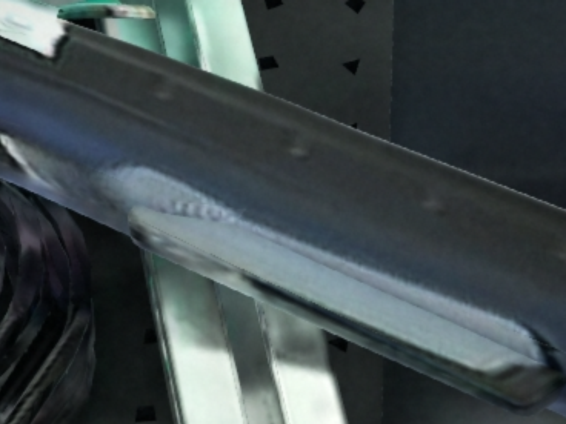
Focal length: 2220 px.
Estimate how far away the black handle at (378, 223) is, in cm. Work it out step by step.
Actual size ≈ 5.1 cm
Endpoints: (329, 331), (412, 150)
Apparent size = √((412 − 329)² + (331 − 150)²) = 199 px
Depth = focal length × actual size ÷ apparent size = 2220 × 5.1 ÷ 199 = 56.9 cm
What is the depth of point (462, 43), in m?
0.69
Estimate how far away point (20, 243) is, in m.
0.59
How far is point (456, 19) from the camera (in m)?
0.69
